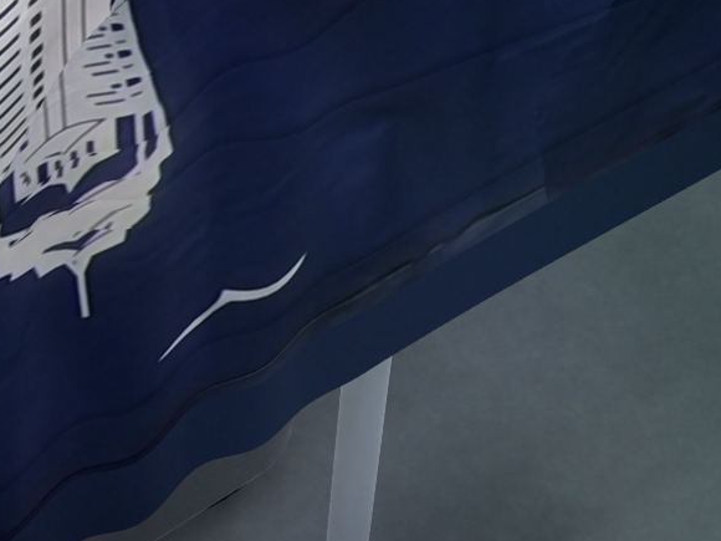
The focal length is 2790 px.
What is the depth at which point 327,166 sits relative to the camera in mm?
1637

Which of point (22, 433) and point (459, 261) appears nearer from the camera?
point (22, 433)

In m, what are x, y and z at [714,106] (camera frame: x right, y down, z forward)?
(0.243, -0.113, 1.922)

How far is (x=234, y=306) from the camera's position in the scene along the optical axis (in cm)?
170.9

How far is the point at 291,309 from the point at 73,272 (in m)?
0.24

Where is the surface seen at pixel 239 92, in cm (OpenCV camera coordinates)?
(-6.5, -9.5, 150.0)

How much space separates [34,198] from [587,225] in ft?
2.01

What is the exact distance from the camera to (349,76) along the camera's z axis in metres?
1.57

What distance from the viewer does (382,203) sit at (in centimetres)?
172.5

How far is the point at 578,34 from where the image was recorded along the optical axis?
5.590ft

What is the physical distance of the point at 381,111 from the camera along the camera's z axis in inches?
63.76

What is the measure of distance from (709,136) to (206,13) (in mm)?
633

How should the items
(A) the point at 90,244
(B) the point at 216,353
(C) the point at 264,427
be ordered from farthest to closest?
1. (C) the point at 264,427
2. (B) the point at 216,353
3. (A) the point at 90,244

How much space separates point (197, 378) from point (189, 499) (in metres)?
0.69

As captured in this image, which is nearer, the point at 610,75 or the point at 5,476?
the point at 5,476

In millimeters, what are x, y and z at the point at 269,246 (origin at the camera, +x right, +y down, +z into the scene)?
(-54, -14, 1659)

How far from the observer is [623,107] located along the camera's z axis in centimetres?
183.5

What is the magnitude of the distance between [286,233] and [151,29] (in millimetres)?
309

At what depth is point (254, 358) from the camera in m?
1.78

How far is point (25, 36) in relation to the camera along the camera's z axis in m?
1.32

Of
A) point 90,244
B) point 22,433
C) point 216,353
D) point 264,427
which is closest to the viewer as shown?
point 90,244

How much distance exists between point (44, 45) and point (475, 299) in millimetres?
660
